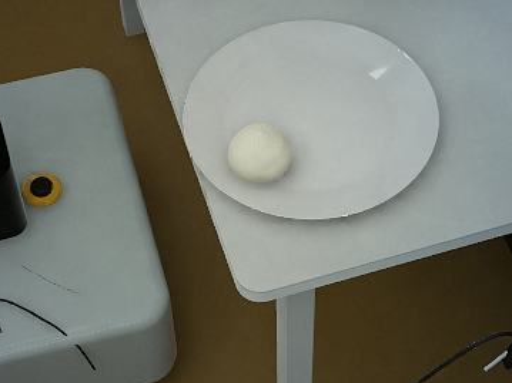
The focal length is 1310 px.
What's the camera depth reading for the white plate? In feet, please. Reply in plain English. 5.3 feet or so.
narrower than 0.13 feet, the white steamed baozi? (Y/N) N.
